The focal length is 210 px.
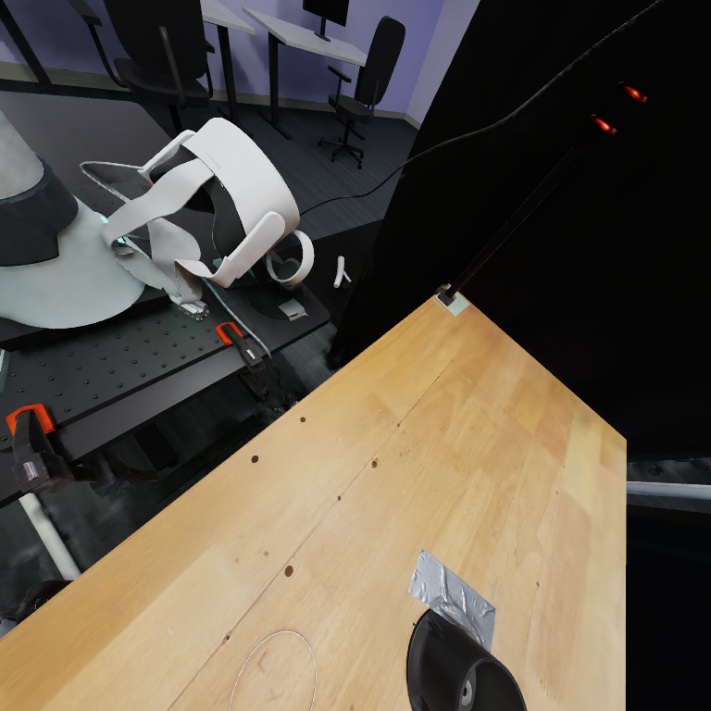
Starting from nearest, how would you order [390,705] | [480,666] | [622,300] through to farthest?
[390,705] < [480,666] < [622,300]

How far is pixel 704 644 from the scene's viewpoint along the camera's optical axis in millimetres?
412

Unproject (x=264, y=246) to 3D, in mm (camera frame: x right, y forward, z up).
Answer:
(-120, 281, 144)

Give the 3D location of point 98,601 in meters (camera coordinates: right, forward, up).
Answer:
(-0.245, 0.203, -0.234)

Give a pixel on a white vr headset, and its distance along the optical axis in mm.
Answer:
(255, 218), 265 mm

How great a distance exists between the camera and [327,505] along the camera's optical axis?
29.0cm

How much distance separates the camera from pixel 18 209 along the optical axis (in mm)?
186

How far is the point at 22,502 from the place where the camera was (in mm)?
729

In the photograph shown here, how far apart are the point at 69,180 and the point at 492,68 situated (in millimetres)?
830

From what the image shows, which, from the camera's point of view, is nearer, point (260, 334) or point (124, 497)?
point (260, 334)

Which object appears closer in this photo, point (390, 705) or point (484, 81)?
point (390, 705)

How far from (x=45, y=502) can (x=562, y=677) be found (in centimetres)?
147.3

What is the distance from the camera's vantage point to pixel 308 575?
9.96 inches

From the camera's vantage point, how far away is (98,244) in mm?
254

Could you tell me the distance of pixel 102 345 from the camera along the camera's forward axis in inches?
11.97

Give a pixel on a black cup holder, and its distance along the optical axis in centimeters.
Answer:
(435, 642), 24.3 centimeters

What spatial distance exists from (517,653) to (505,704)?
0.267 ft

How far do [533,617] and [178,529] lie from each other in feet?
1.591

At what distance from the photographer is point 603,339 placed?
0.496 m
